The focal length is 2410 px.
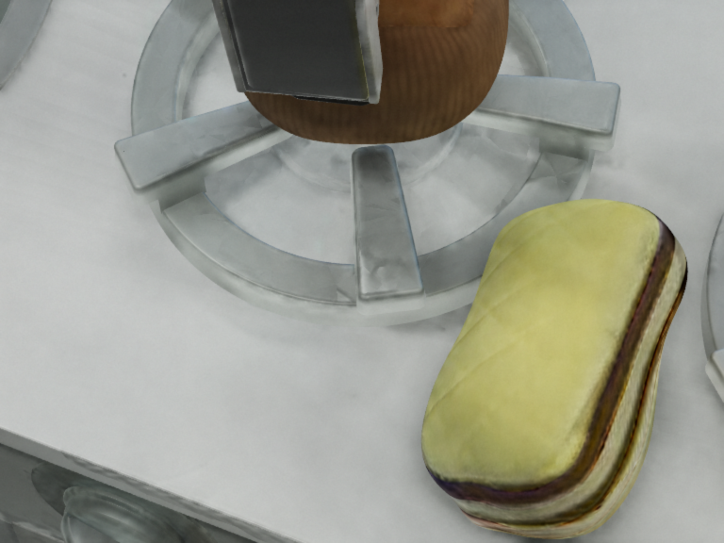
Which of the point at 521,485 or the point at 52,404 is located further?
the point at 52,404

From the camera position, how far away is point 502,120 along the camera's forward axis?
0.656 metres

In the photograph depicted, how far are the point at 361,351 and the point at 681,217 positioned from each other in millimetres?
97

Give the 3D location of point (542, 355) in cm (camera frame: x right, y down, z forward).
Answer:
(4.4, 2.1, 59.1)

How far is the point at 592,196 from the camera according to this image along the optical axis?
67.0cm

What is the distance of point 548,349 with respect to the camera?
1.940 feet

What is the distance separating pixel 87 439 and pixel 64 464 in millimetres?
12

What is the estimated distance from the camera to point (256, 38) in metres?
0.520

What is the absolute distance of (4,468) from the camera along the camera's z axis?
0.688m

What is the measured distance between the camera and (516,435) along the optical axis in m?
0.584

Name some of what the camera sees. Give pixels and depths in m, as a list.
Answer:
- yellow striped plushy (576,403): 0.586 m

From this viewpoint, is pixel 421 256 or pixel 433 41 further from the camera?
pixel 421 256

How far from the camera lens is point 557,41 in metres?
0.680

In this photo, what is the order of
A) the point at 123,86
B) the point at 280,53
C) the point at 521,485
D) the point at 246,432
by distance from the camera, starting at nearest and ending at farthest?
the point at 280,53
the point at 521,485
the point at 246,432
the point at 123,86

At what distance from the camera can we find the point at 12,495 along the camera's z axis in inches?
27.84

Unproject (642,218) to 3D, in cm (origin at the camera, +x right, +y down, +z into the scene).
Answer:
(7.1, -1.3, 61.0)

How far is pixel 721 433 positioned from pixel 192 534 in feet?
0.488

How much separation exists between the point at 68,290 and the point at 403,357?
95 mm
